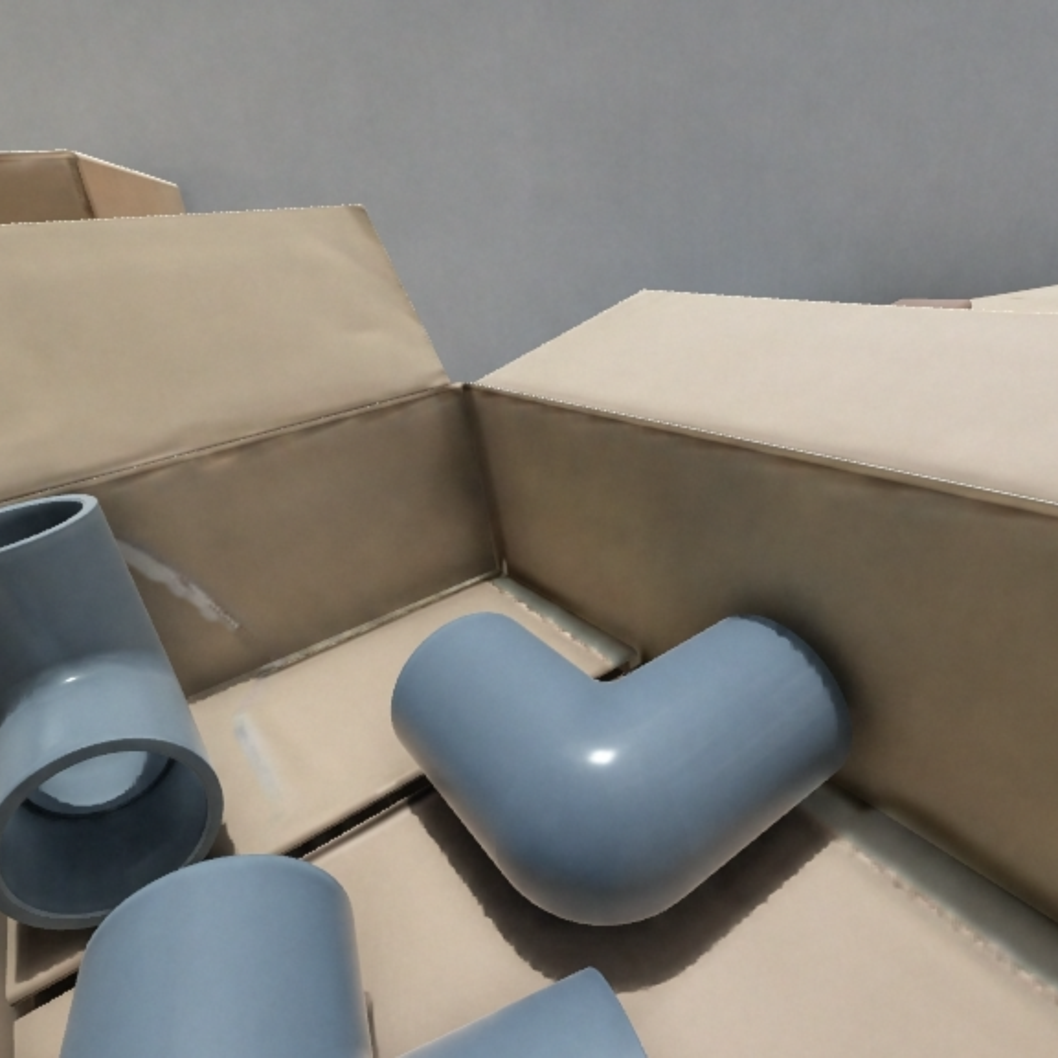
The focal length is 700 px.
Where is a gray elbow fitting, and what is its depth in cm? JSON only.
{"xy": [641, 765], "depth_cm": 7.8}
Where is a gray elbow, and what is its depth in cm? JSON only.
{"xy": [100, 709], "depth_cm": 9.1}
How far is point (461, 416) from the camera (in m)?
0.156
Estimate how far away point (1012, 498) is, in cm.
6.7
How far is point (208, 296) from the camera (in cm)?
13.8
